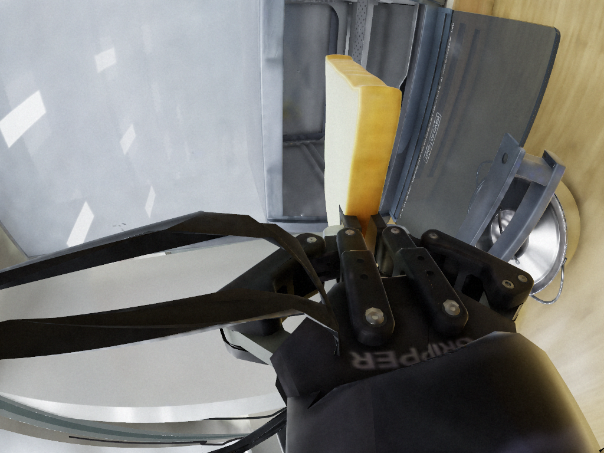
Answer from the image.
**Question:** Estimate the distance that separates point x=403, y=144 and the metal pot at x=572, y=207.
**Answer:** around 20.7 cm

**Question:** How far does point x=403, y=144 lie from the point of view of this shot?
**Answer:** around 30.5 cm

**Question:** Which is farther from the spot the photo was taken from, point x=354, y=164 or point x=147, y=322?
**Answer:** point x=354, y=164

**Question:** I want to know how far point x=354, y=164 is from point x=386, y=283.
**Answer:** around 5.8 cm

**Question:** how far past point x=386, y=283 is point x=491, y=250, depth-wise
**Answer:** around 10.3 cm

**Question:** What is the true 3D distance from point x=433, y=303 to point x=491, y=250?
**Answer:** around 17.5 cm

